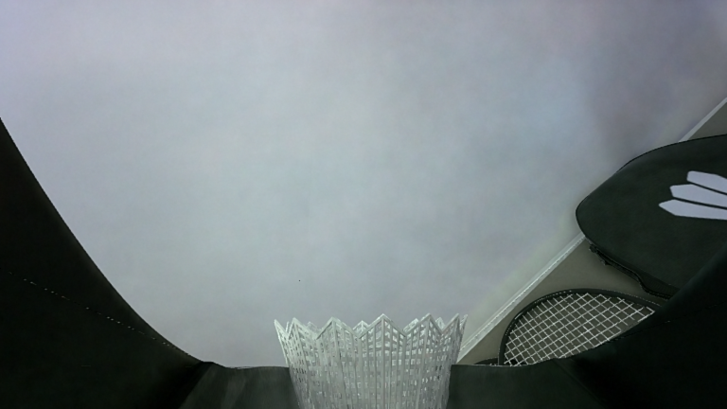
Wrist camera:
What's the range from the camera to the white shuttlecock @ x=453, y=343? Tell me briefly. The white shuttlecock @ x=453, y=343 lies at roughly 3.2 inches from the camera.
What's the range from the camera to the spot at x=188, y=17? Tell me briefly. The spot at x=188, y=17 lies at roughly 12.9 inches from the camera.
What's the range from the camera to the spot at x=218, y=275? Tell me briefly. The spot at x=218, y=275 lies at roughly 15.6 inches from the camera.
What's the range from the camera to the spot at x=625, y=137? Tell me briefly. The spot at x=625, y=137 lies at roughly 17.0 inches from the camera.
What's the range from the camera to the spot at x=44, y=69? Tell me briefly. The spot at x=44, y=69 lies at roughly 12.6 inches from the camera.
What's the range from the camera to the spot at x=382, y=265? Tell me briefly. The spot at x=382, y=265 lies at roughly 16.7 inches from the camera.
